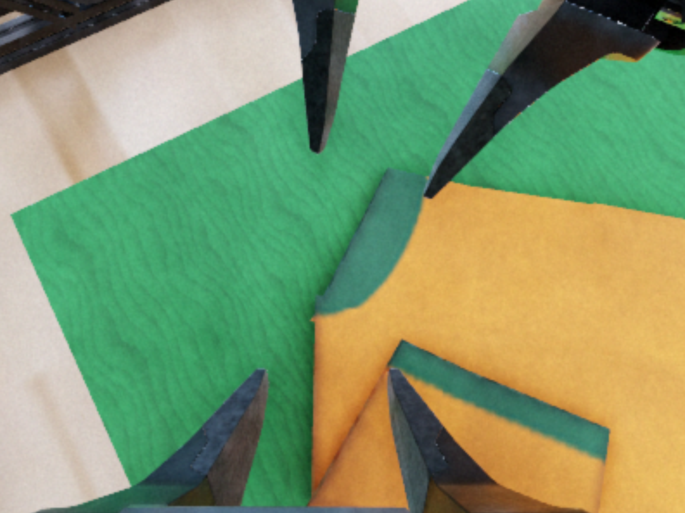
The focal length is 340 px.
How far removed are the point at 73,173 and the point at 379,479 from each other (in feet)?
1.03

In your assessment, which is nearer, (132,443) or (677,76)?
(132,443)

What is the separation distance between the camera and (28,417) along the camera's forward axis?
228 mm

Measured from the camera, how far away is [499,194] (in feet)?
0.62

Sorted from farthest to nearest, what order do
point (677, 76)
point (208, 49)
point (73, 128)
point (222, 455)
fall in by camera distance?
point (208, 49) > point (73, 128) > point (677, 76) > point (222, 455)

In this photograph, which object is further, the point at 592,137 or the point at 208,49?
the point at 208,49

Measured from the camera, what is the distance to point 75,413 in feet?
0.75

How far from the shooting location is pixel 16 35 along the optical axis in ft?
0.94

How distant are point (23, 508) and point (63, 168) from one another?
0.24 metres

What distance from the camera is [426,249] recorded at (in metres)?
0.18

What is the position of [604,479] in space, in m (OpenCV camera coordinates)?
(0.116, 0.099, 0.142)

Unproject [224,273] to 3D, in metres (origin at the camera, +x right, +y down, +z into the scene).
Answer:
(-0.063, 0.010, 0.180)

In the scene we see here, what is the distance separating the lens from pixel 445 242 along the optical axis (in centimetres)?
17.9

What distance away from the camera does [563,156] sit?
20.6cm

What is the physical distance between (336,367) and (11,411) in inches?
9.60

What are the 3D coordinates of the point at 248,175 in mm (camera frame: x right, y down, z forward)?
(-53, -45, 195)

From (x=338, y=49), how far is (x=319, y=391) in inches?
5.62

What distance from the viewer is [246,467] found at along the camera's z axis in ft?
0.37

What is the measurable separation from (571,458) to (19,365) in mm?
342

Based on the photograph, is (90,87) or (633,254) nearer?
(633,254)

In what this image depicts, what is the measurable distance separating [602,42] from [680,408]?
0.543 feet

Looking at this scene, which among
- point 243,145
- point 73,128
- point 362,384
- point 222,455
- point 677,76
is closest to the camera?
point 222,455

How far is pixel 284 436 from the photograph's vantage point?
15.9 centimetres
